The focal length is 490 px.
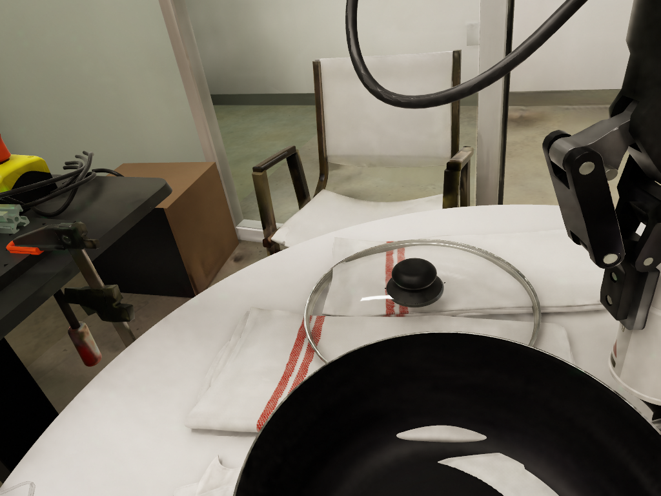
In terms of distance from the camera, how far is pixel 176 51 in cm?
169.9

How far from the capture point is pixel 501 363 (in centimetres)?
35.1

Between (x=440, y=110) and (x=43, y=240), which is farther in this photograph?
(x=440, y=110)

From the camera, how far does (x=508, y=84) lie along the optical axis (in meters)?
1.37

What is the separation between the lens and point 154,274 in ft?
5.84

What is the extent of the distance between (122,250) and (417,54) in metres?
1.19

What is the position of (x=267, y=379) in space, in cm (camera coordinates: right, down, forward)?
(-6.1, 12.7, 47.2)

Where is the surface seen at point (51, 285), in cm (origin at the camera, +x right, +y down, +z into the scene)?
(-28.4, 3.8, 49.6)

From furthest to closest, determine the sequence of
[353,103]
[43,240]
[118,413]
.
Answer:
[353,103] > [43,240] > [118,413]

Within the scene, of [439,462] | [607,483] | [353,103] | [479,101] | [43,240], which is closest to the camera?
[607,483]

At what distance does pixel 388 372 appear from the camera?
371 mm

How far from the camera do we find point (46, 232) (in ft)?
1.65

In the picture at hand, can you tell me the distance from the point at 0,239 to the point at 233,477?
0.39m

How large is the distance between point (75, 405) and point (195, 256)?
50.76 inches

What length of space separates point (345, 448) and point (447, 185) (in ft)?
2.84

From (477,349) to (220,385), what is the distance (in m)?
0.25

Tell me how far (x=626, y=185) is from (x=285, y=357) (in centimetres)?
35.9

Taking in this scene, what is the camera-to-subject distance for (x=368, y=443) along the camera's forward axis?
15.44 inches

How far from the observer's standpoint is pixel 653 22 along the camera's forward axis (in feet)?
0.55

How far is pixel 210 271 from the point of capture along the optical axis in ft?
6.10

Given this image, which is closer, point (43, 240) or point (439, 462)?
point (439, 462)

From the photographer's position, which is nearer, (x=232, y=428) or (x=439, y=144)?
(x=232, y=428)

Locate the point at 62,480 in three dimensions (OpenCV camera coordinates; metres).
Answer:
(-0.231, 0.201, 0.422)
